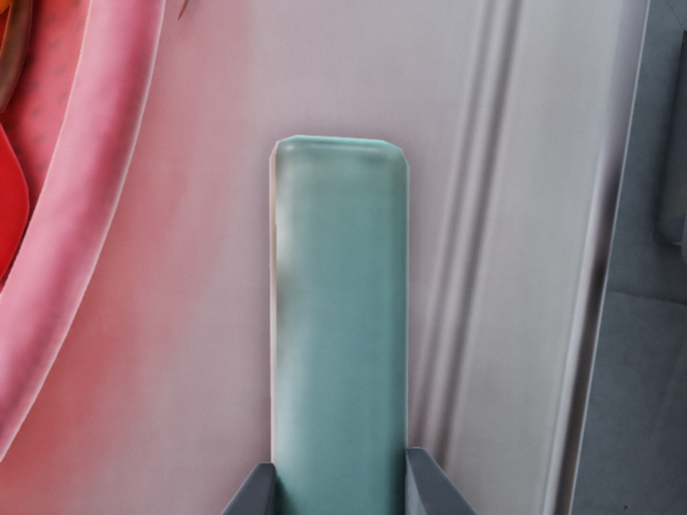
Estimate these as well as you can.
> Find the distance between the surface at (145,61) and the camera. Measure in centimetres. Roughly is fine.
10 cm
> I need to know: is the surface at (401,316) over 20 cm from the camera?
no
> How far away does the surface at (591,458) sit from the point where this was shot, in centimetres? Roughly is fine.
38 cm
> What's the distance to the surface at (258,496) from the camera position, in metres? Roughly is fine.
0.10 m
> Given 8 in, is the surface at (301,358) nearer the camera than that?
yes
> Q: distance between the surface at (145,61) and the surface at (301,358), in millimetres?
48 mm
